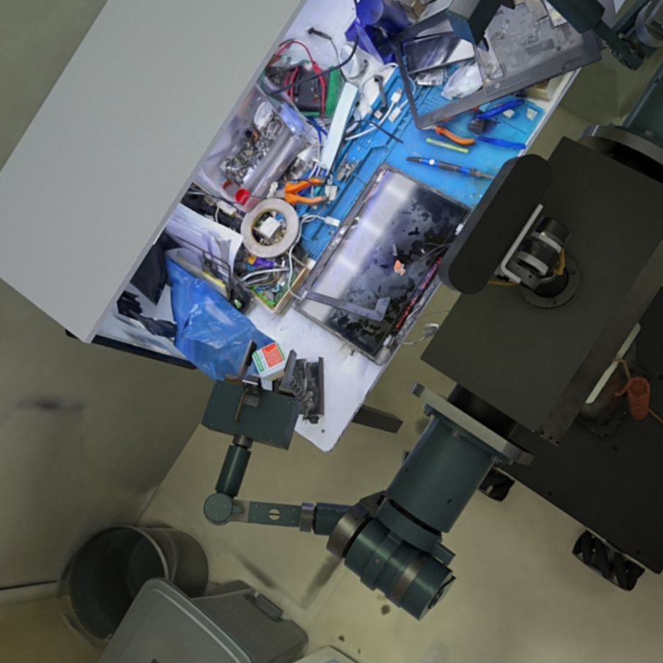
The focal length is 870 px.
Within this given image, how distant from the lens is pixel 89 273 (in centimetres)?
136.9

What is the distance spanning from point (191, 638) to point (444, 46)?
139.0 cm

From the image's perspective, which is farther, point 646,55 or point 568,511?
point 568,511

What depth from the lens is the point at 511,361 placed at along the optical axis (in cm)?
99.3

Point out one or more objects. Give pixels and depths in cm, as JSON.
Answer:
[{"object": "dark blue cylinder", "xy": [380, 17], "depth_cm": 158.7}, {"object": "black laptop screen panel", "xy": [365, 260], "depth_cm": 169.1}]

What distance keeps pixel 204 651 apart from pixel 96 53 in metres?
1.295

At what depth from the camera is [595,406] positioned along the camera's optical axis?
4.975 ft

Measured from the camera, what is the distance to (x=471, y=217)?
0.886m

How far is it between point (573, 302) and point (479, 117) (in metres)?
0.774

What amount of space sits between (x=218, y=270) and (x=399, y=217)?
37.3 cm

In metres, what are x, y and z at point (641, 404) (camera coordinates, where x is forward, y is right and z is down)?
(1.579, 0.563, 0.132)

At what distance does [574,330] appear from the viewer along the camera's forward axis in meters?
0.976

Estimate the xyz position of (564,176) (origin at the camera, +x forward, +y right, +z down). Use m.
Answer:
(1.010, 0.271, -0.180)

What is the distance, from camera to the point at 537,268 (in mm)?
899

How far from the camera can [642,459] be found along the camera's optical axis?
1.911 m

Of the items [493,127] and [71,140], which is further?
[493,127]

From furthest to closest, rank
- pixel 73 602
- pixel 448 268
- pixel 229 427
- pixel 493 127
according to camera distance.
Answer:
pixel 73 602, pixel 493 127, pixel 229 427, pixel 448 268

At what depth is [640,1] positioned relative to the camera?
138.1 centimetres
